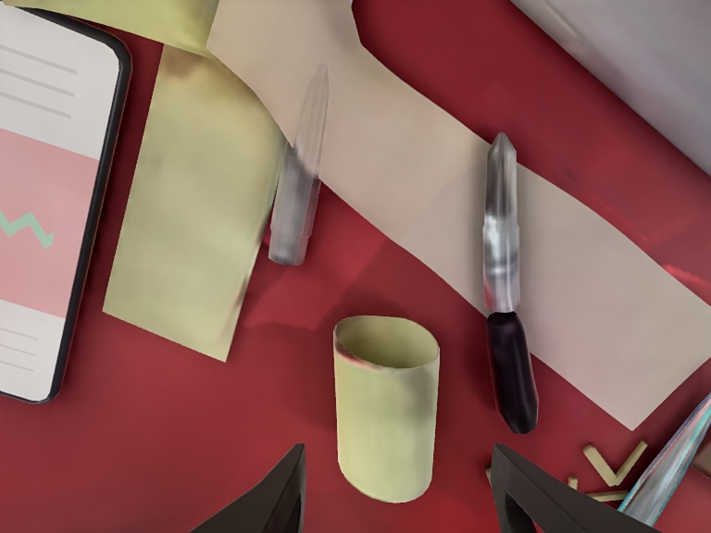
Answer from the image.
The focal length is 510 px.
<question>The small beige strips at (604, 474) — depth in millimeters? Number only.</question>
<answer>211</answer>
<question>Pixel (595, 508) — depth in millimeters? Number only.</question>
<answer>107</answer>
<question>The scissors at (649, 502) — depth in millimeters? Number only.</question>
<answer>210</answer>
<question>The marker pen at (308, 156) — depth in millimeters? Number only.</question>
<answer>165</answer>
